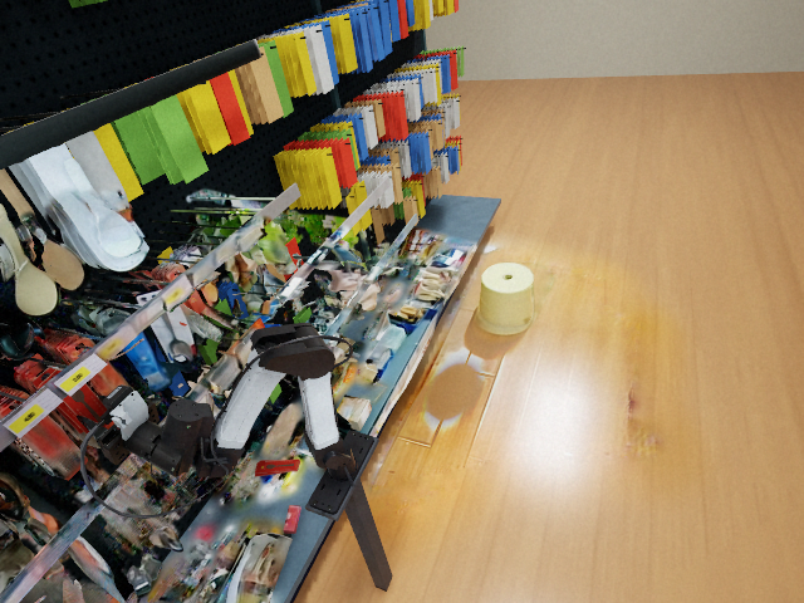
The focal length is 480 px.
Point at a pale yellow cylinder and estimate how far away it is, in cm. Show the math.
Location: (506, 309)
Edge pixels: (506, 261), (506, 326)
Size in pixels = 326 - 261 = 65 px
True size ≈ 32.2 cm
Depth = focal length * true size / size in pixels = 480 * 32.2 / 65 = 237.8 cm
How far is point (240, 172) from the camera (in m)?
1.481
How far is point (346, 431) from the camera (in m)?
1.658
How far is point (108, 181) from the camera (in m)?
0.892
